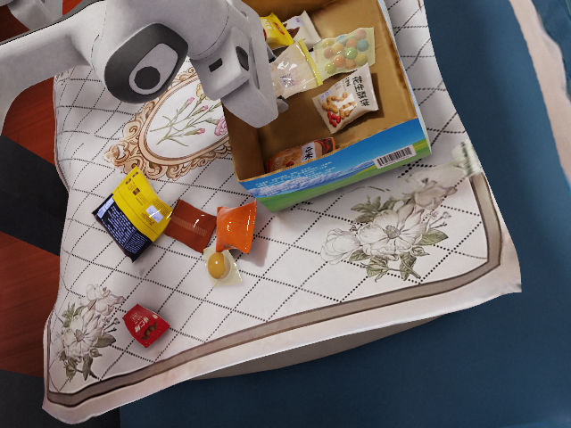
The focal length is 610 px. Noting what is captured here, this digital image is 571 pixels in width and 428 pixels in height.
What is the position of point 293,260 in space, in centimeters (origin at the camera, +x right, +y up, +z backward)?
(1.1, -6.7, -86.5)

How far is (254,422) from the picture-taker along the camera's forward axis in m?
1.135

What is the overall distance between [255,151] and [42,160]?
0.735 meters

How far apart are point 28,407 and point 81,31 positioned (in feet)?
2.459

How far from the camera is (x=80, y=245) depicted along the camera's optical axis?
1.072m

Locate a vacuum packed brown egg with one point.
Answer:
[222, 272]

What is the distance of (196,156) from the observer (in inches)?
40.58

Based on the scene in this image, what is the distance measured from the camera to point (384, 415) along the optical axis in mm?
1054

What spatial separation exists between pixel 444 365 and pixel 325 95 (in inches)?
19.96

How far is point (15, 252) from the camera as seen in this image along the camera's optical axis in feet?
7.749

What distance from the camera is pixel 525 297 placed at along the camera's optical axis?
3.436 feet

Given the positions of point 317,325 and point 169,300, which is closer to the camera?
point 317,325

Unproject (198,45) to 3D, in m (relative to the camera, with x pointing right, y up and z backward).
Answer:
(-0.109, 0.212, -0.766)

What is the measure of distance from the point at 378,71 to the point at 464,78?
1.291 ft

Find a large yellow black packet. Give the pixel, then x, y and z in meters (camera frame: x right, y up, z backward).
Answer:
(138, 211), at (-0.243, 0.004, -1.006)

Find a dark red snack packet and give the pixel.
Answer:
[197, 232]

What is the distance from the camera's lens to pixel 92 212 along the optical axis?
1081mm

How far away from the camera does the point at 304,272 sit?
33.55 inches

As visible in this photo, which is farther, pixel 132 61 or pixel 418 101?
pixel 418 101

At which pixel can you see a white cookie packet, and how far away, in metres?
(354, 94), 0.886 metres

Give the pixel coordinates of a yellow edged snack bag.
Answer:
[298, 77]

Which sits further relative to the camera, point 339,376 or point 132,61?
point 339,376

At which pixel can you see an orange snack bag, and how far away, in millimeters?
(235, 228), 877 millimeters
